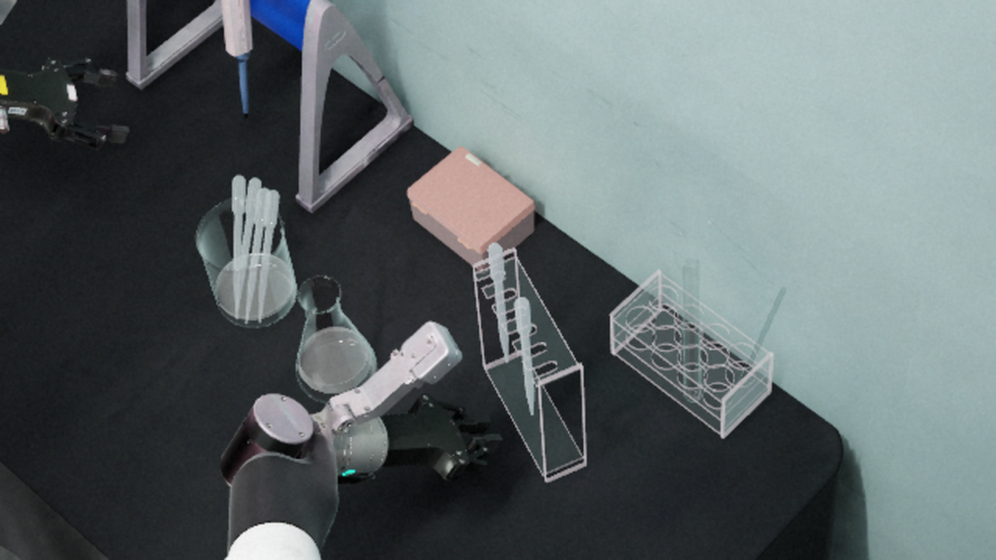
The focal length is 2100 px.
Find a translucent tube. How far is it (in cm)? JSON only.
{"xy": [251, 190], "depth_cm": 219.0}
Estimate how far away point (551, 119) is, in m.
2.147
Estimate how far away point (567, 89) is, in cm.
207.9
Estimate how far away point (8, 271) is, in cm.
232.4
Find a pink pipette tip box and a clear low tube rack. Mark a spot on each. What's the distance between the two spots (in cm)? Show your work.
Pink pipette tip box: pixel (470, 189), depth ≈ 228.0 cm
Clear low tube rack: pixel (632, 336), depth ≈ 221.6 cm
Gap in the image plane ≈ 23.4 cm
Depth gap = 228.0 − 221.6 = 6.4 cm
Straight-line distance = √(gap in the image plane² + depth gap²) = √(23.4² + 6.4²) = 24.3 cm
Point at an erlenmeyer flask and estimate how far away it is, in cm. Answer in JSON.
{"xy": [343, 355], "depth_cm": 215.1}
